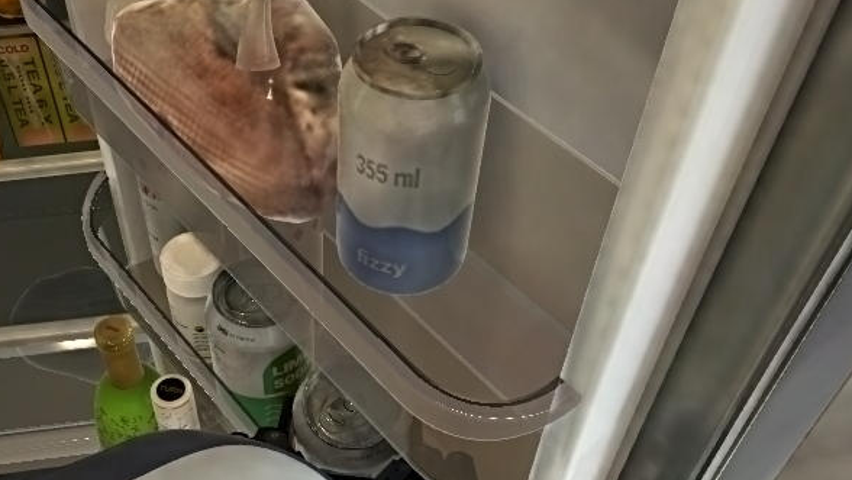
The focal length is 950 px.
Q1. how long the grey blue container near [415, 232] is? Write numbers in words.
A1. thirteen centimetres

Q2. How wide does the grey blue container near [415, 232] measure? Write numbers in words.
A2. six centimetres

